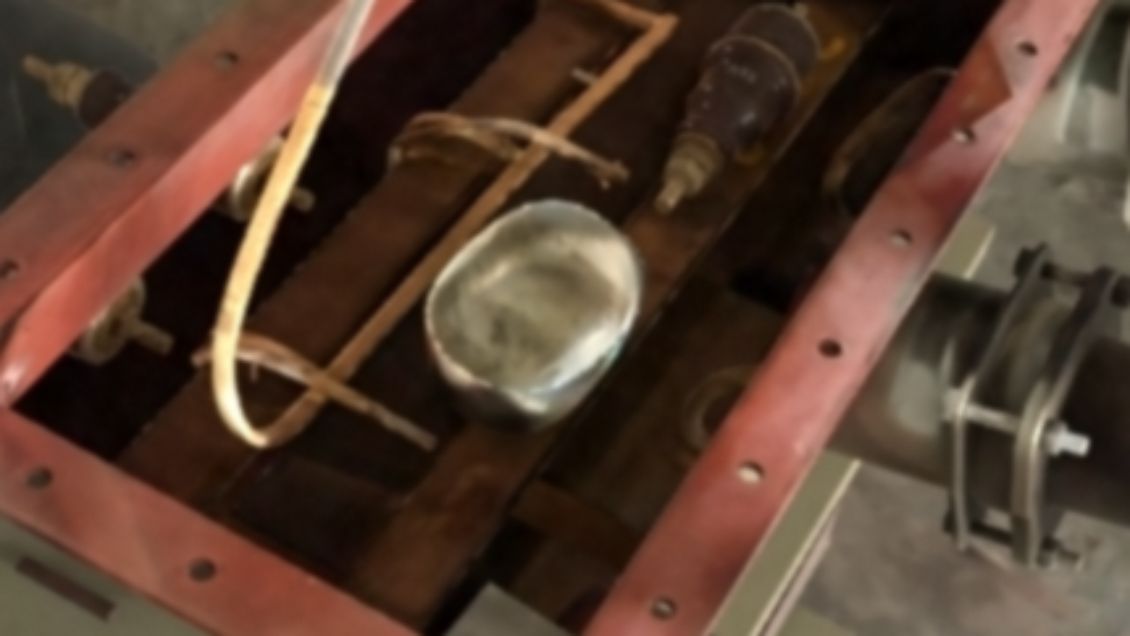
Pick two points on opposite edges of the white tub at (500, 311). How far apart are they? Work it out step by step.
Physical size ≈ 8.8 cm
Edge pixels: (451, 263), (606, 366)
Size in pixels = √((606 - 451)² + (366 - 263)²) = 186 px
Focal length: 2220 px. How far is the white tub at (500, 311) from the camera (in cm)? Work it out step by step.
Depth = focal length · physical size / size in pixels = 2220 · 8.8 / 186 = 105.0 cm
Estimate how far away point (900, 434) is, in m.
1.016
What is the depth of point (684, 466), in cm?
111.3
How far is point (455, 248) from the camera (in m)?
1.055
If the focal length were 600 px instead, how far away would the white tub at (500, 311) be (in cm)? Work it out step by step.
Depth = focal length · physical size / size in pixels = 600 · 8.8 / 186 = 28.4 cm
